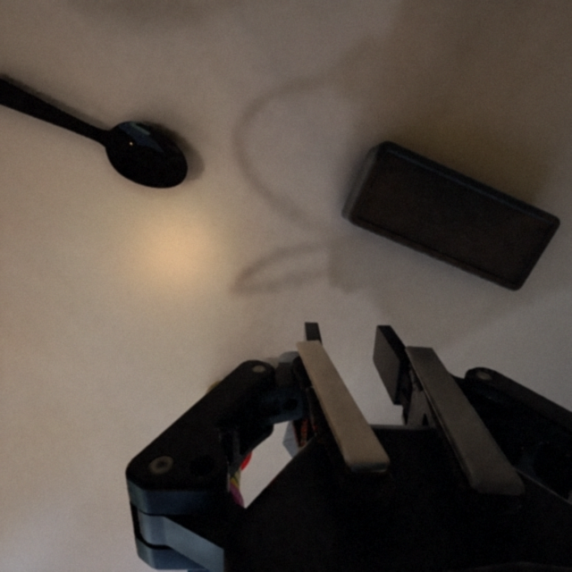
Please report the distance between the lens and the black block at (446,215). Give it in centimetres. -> 20.0 centimetres
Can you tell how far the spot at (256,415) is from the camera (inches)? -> 4.7 inches
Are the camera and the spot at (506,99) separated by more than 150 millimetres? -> yep
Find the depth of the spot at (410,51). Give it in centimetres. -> 20.1 centimetres
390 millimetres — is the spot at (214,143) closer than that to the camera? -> yep
